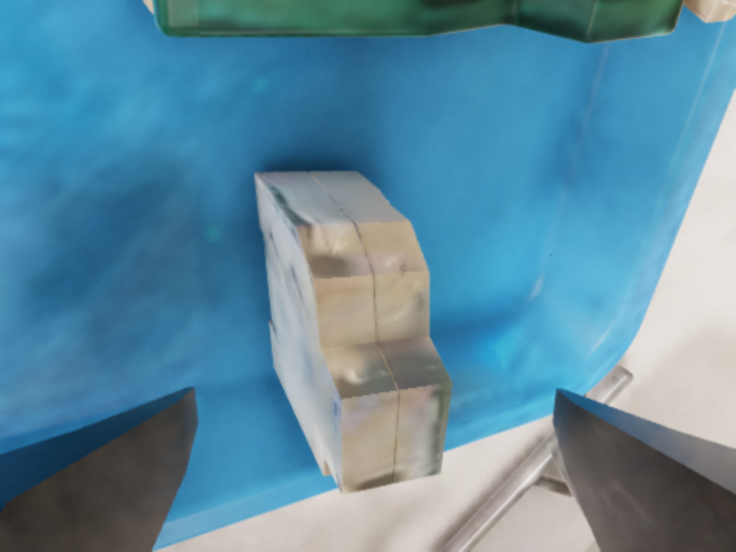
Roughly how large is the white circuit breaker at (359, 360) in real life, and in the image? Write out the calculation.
Physical size ~ 7.8 cm
Edges: (320, 171), (386, 485)
Size in the image = sqrt((386 - 320)**2 + (485 - 171)**2) = 321 px
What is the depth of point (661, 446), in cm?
13.0
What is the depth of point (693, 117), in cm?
21.5
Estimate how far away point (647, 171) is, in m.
0.229
